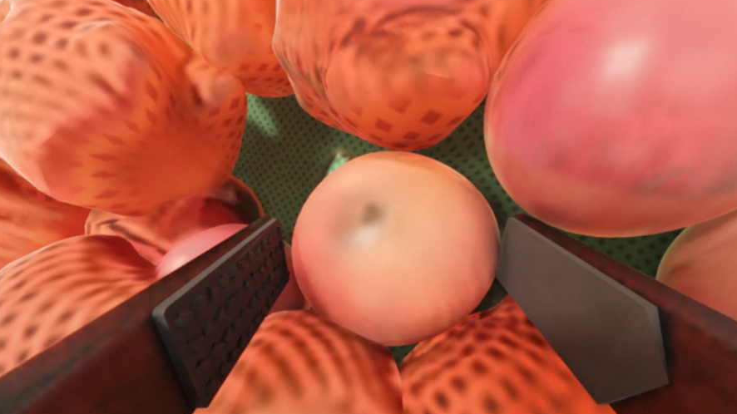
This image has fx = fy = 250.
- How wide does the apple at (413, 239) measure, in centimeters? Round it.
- From the image, the width of the apple at (413, 239) is estimated at 7 centimeters.
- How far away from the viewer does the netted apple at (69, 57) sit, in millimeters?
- In camera coordinates, the netted apple at (69, 57) has a depth of 78 millimeters.
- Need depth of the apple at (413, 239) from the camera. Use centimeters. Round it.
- From the lens, the apple at (413, 239) is about 7 centimeters away.
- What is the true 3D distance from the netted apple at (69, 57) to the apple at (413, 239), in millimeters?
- The real-world distance between the netted apple at (69, 57) and the apple at (413, 239) is approximately 122 millimeters.
